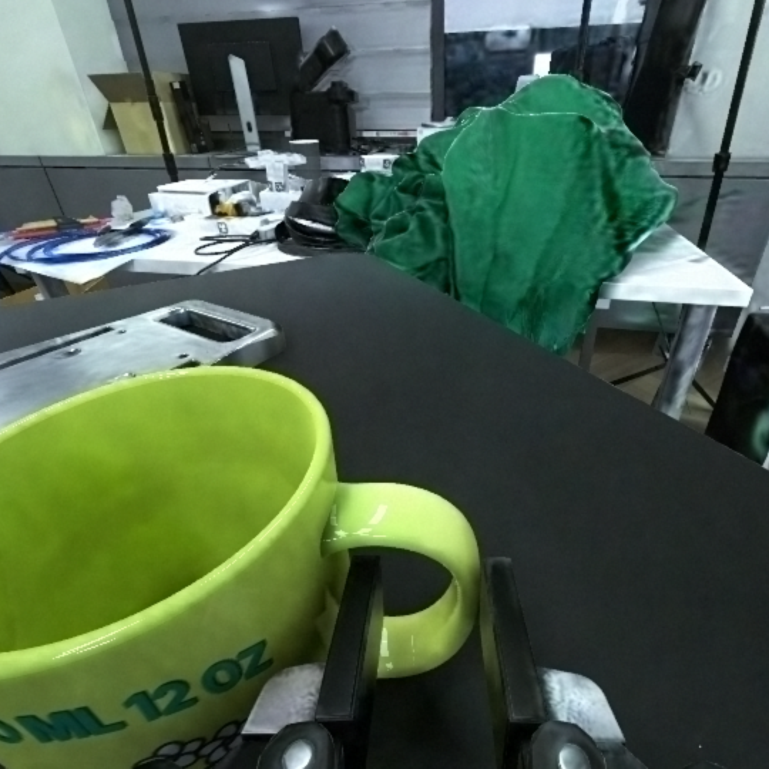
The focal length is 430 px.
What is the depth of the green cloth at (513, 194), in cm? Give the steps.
True size: about 33.0 cm
Edge pixels: (431, 133), (619, 273)
Size in pixels = sqrt((619 - 431)^2 + (273 - 133)^2) = 234 px
Depth = focal length * true size / size in pixels = 430 * 33.0 / 234 = 60.6 cm
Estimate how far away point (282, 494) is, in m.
0.15
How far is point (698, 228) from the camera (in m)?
1.58
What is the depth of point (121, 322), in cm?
34.8
